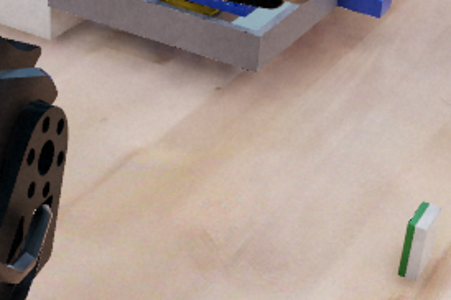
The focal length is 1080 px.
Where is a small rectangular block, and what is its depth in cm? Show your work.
Location: (415, 262)
Edges: (410, 279), (427, 203)
Apparent size = √((427 − 410)² + (279 − 203)²) = 78 px
Physical size ≈ 4.1 cm
Depth = focal length × physical size ÷ apparent size = 1080 × 4.1 ÷ 78 = 56.8 cm
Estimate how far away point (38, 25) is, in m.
0.730
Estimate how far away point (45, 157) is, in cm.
36.5
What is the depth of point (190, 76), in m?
0.720
